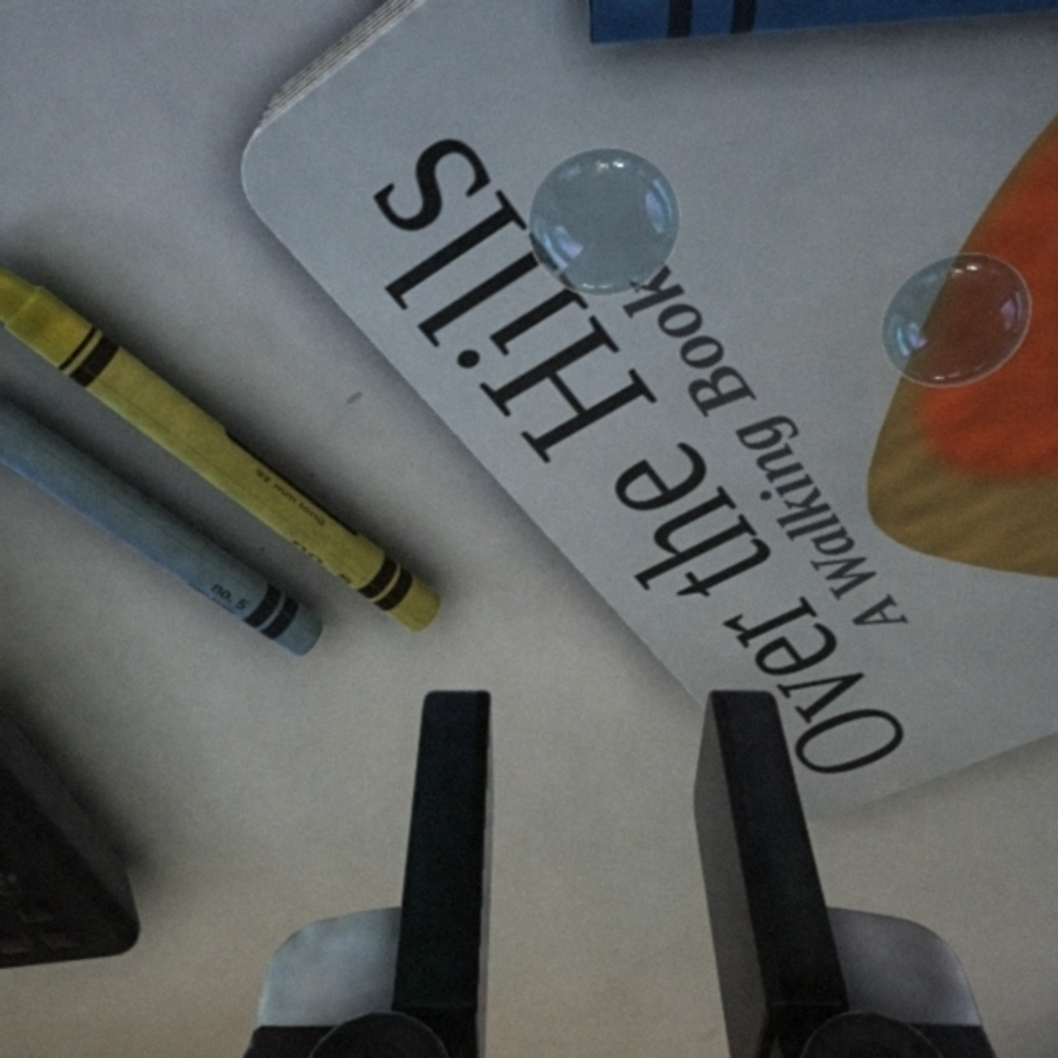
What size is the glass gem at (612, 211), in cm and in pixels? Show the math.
True size ≈ 1.8 cm
Opposite edges: (549, 275), (657, 167)
Apparent size = √((657 − 549)² + (275 − 167)²) = 153 px
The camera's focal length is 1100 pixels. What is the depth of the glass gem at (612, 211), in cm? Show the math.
Depth = focal length × true size / apparent size = 1100 × 1.8 / 153 = 12.9 cm
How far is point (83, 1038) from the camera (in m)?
0.306
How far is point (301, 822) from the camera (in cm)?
24.1
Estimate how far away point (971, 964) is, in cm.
27.9
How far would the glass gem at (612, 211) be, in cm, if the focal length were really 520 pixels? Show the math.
Depth = focal length × true size / apparent size = 520 × 1.8 / 153 = 6.1 cm
